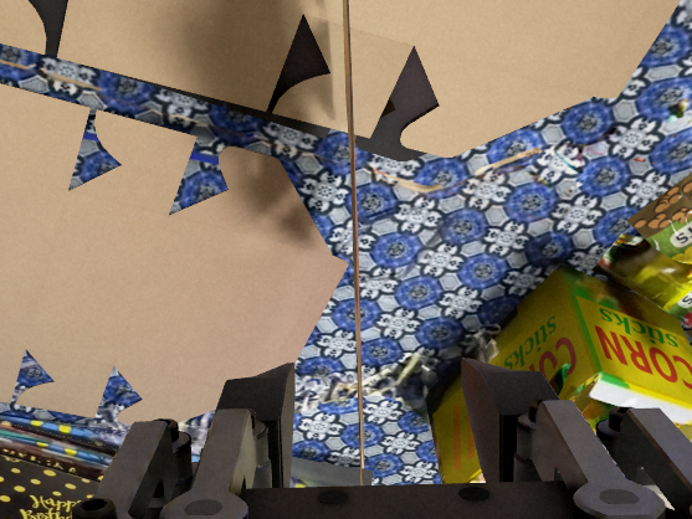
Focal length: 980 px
distance camera to pixel (5, 293): 74.5 cm
viewer distance to pixel (285, 361): 82.3 cm
true distance pixel (59, 452) to pixel (651, 11): 59.4 cm
closer one (pixel (651, 11), pixel (585, 399)): pixel (651, 11)
